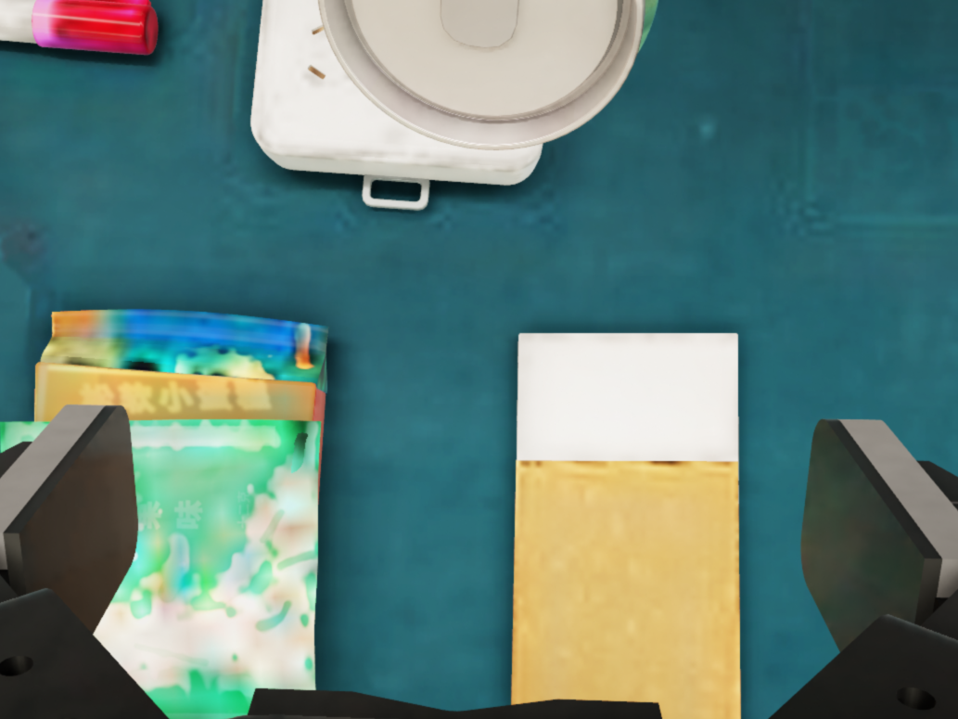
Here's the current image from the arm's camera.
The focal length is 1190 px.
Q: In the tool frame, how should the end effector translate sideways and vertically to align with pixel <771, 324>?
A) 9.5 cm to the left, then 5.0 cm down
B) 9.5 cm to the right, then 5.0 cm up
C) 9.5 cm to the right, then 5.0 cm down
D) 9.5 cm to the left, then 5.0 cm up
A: C
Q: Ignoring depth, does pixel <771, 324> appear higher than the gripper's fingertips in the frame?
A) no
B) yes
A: B
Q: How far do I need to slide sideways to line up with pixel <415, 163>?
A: 1.8 cm to the left
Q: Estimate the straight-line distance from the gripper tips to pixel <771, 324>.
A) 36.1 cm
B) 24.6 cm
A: B
